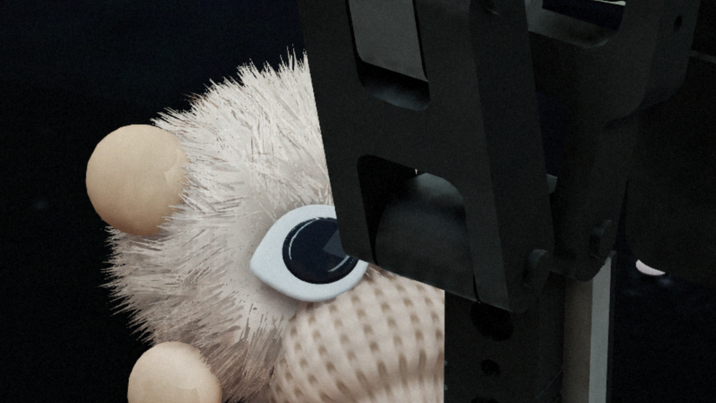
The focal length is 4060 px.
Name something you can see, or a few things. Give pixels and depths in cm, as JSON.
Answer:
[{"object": "plush keychain", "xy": [258, 191], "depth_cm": 62.7}]

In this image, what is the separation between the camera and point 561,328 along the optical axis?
0.531 metres

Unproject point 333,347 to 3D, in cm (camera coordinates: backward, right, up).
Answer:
(-62.1, -0.4, -2.2)

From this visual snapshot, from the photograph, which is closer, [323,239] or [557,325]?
[557,325]

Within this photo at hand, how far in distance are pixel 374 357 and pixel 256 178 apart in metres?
0.033

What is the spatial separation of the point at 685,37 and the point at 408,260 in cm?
4.5

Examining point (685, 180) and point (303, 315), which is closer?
point (685, 180)

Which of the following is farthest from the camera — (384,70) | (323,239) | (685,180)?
(323,239)

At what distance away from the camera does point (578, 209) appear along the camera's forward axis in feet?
1.683

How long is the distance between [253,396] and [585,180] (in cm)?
13.6

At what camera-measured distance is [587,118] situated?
51.0 cm

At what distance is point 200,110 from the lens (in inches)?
25.13

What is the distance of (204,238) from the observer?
24.64 inches

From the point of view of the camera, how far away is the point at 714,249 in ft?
1.915

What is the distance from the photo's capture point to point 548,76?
51.2 cm

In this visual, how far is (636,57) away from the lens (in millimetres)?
505

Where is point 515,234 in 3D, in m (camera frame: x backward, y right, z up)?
(-0.496, 0.019, -0.004)
